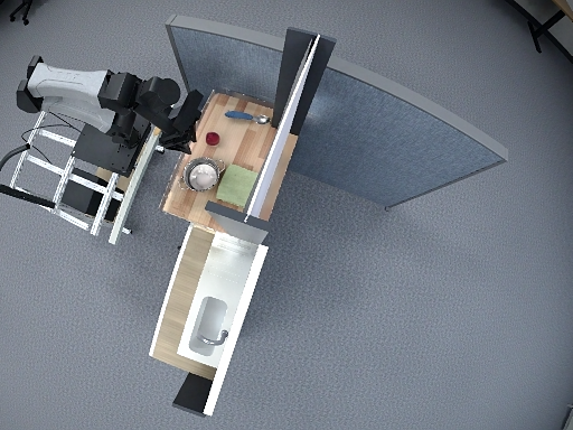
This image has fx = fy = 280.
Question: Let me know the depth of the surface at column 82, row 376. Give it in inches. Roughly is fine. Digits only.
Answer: 44

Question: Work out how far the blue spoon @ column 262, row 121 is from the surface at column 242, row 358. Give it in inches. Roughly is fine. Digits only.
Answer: 43

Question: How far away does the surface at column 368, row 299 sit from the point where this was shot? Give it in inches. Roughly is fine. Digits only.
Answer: 54

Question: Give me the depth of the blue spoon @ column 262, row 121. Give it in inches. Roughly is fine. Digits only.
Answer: 32

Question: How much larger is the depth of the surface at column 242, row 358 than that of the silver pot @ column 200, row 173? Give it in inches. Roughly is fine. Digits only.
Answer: 19

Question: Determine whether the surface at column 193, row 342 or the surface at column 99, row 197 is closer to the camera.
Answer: surface at column 193, row 342

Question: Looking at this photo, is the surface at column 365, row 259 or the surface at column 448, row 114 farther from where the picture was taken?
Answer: surface at column 365, row 259

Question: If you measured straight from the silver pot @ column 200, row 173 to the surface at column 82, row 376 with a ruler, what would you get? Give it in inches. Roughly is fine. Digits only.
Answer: 56

